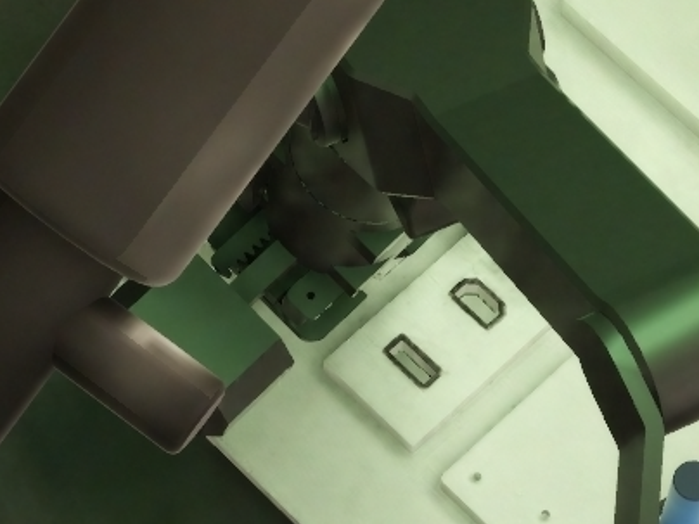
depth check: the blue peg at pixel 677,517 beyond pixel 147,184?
Yes
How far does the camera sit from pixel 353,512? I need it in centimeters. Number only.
120.7
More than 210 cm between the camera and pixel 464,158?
No
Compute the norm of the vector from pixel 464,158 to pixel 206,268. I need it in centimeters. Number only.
23.0
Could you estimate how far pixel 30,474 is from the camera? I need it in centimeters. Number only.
121.9
